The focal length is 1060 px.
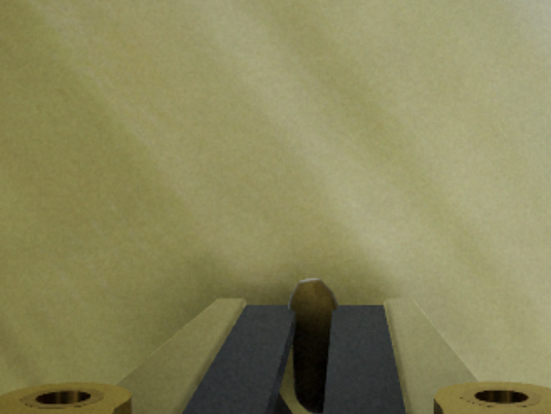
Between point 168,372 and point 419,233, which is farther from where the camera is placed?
point 419,233

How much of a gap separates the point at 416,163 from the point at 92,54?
5.6cm

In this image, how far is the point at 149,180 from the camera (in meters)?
0.176

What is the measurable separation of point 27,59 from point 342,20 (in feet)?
0.170

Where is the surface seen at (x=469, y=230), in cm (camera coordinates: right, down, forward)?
(3.2, 0.4, 17.3)

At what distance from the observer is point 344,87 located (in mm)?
173

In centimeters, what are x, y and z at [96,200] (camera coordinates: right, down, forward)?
(-2.9, -0.1, 17.7)

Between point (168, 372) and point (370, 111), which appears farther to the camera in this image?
point (370, 111)

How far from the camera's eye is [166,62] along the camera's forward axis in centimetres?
17.4

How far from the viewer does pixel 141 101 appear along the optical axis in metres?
0.175

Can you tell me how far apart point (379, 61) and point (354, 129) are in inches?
0.47

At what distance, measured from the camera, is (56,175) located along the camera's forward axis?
0.177m

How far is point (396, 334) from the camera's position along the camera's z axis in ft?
0.418

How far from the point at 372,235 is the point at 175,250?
0.033 meters

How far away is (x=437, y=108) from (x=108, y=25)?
0.056m

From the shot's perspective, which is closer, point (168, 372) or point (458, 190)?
point (168, 372)

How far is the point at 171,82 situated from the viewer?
17.5 centimetres

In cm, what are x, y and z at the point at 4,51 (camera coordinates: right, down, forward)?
(-4.4, -2.6, 17.6)

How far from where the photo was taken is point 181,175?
0.576 feet

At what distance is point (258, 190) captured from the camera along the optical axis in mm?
175

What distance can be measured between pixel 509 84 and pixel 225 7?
0.158 ft
